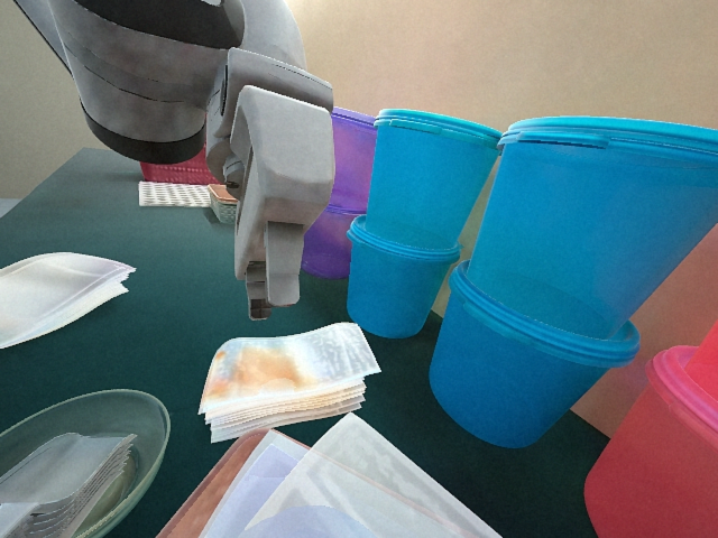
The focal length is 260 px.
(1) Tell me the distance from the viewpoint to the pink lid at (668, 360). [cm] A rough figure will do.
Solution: 25 centimetres.
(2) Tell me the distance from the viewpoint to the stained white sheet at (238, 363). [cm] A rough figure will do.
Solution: 33 centimetres.
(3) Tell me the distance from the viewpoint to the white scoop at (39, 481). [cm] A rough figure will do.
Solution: 20 centimetres.
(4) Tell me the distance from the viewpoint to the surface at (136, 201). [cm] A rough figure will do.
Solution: 96 centimetres.
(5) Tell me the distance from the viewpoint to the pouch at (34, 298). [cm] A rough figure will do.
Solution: 39 centimetres.
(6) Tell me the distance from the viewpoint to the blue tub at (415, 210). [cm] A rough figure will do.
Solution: 39 centimetres.
